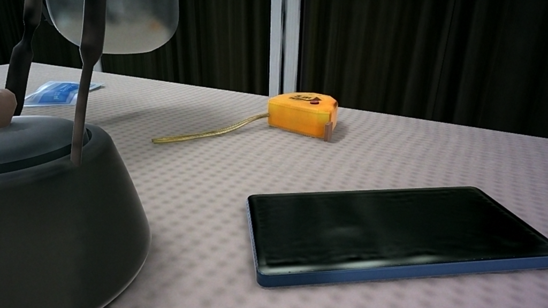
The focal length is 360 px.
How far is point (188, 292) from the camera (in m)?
0.156
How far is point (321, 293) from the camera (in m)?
0.158
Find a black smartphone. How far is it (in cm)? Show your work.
Location: (436, 237)
Opposite edges: (251, 241), (525, 222)
Span in pixels = √((525 − 251)² + (241 − 222)²) = 275 px
True span ≈ 15.4 cm
Depth = focal length × true span / span in pixels = 360 × 15.4 / 275 = 20.2 cm
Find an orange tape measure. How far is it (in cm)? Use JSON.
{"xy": [296, 119], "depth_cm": 35.9}
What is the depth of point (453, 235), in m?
0.186
